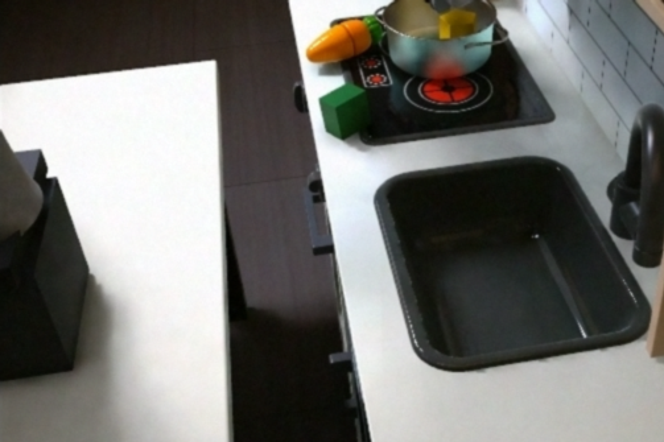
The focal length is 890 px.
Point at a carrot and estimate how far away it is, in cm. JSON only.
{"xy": [337, 44], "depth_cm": 95.0}
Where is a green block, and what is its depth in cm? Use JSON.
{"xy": [353, 114], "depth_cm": 84.9}
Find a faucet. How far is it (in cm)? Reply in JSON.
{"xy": [646, 141], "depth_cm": 59.7}
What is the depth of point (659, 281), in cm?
59.1
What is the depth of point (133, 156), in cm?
106.0
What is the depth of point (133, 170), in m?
1.036
